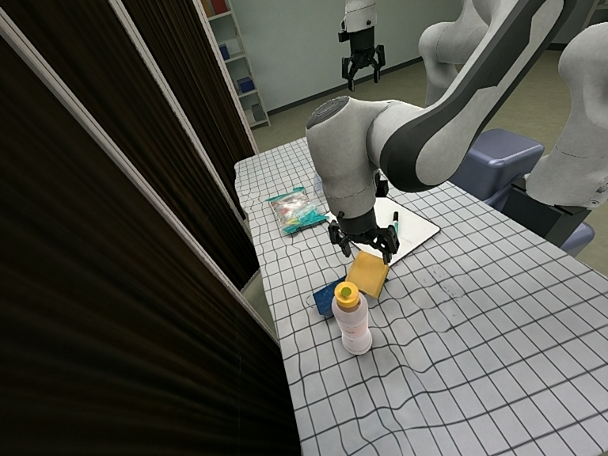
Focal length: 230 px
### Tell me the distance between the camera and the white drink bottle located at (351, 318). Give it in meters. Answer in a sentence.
The distance between the lens and the white drink bottle located at (351, 318) is 0.38 m.

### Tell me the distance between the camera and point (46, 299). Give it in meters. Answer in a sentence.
The distance between the lens and point (46, 299) is 0.23 m.

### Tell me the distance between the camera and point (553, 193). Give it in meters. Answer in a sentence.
The distance between the lens and point (553, 193) is 0.63 m.

